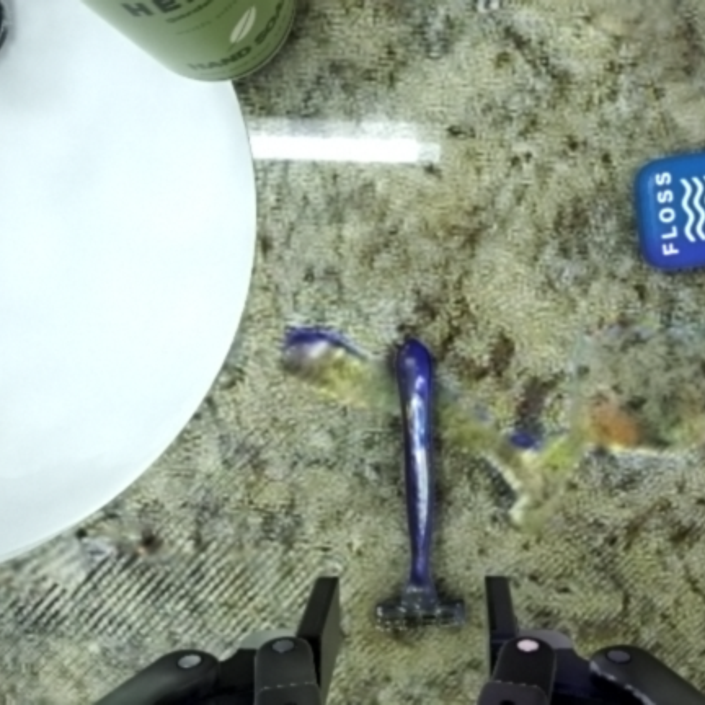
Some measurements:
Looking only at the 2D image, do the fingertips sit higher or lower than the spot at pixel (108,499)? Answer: Lower.
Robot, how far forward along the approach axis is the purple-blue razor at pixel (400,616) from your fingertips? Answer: 10.2 centimetres.
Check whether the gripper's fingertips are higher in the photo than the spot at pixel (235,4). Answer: No.
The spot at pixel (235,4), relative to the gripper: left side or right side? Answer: Left.
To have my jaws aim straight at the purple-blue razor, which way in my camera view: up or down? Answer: Down.
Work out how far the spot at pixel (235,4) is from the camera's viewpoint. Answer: 23.5 centimetres.
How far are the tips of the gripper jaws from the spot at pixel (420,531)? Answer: 9.2 centimetres.
